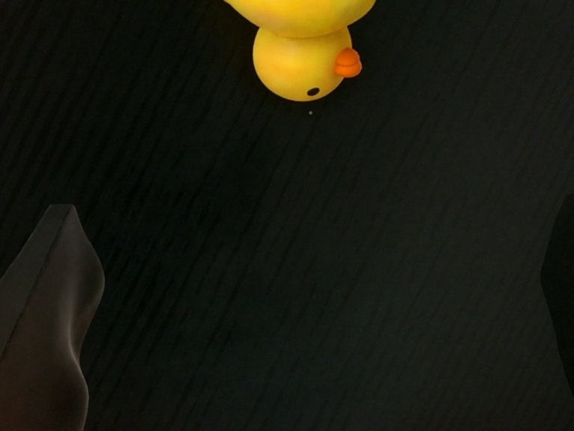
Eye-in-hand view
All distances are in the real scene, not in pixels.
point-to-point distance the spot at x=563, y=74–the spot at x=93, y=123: 15.3 cm
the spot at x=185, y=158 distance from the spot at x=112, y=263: 4.0 cm
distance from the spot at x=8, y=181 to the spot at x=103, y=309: 4.8 cm
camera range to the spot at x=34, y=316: 8.9 cm
